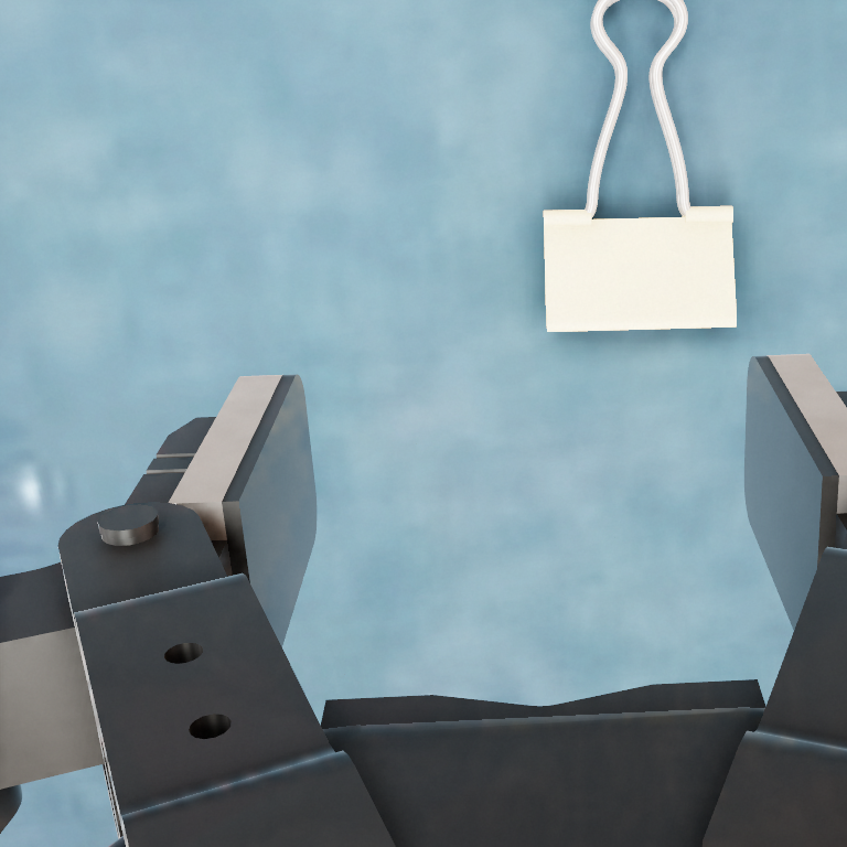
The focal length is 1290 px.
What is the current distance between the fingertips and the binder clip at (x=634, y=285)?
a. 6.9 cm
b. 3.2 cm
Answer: a
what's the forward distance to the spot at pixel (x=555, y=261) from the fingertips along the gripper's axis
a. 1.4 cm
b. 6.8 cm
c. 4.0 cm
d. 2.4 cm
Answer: b
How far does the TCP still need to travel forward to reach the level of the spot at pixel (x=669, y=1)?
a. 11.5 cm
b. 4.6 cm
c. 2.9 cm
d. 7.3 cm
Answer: d
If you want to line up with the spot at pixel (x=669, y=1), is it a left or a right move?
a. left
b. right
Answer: b
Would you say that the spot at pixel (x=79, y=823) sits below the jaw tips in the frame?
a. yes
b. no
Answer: a
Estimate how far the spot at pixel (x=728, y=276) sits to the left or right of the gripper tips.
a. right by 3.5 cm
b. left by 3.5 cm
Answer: a
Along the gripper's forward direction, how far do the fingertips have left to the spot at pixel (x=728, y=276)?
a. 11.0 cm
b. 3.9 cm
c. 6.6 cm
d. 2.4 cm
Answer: c
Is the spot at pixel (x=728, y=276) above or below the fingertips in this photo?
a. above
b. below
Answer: a
